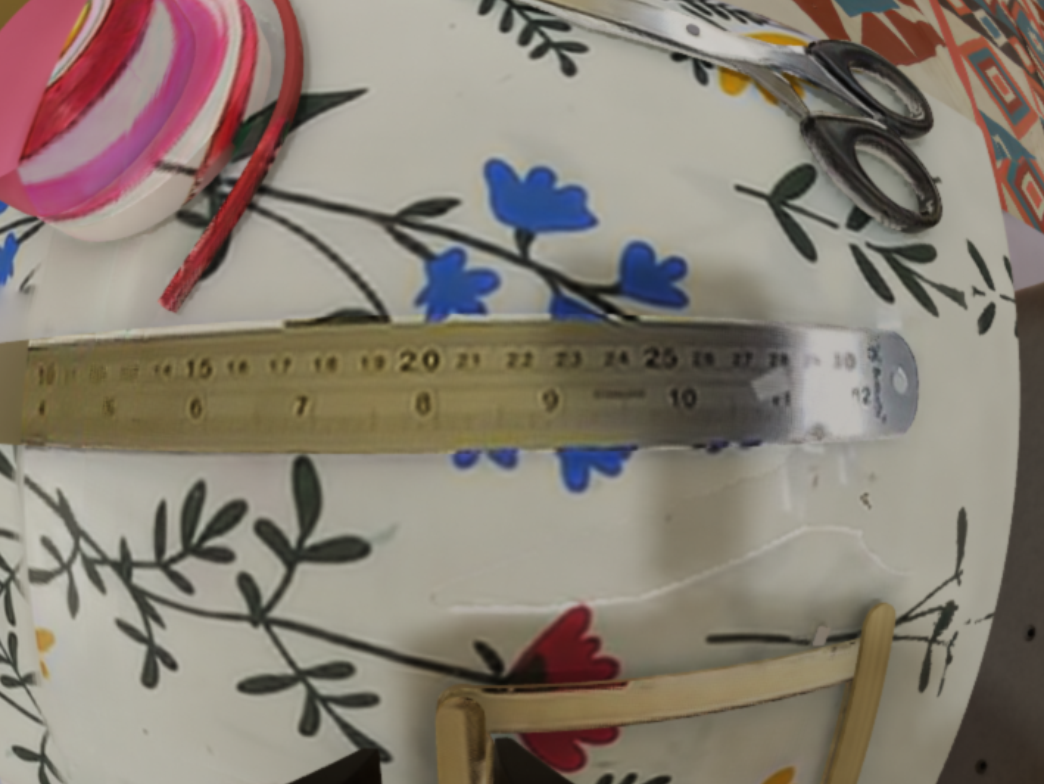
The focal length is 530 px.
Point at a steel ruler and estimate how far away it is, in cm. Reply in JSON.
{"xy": [50, 380], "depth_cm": 10.7}
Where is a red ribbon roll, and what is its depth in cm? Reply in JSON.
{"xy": [111, 24], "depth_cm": 7.8}
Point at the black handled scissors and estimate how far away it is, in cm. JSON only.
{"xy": [685, 31], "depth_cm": 11.1}
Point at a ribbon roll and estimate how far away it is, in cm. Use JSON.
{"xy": [156, 179], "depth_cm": 10.0}
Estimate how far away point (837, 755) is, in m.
0.098
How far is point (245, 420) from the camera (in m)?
0.107
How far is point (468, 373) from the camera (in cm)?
10.7
